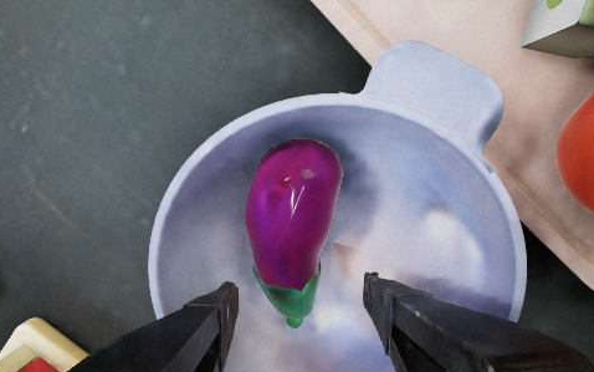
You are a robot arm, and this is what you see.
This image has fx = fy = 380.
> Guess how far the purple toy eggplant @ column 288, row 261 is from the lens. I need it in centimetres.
Roughly 13.9 centimetres from the viewpoint.
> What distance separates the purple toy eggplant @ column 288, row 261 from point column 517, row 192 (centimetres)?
Looks like 9.3 centimetres.
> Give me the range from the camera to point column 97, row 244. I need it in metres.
The camera is 0.186 metres from point column 97, row 244.
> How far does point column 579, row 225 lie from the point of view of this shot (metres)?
Close to 0.159 metres.
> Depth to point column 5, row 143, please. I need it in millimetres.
Somewhere near 183 millimetres.
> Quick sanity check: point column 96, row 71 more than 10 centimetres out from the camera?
Yes
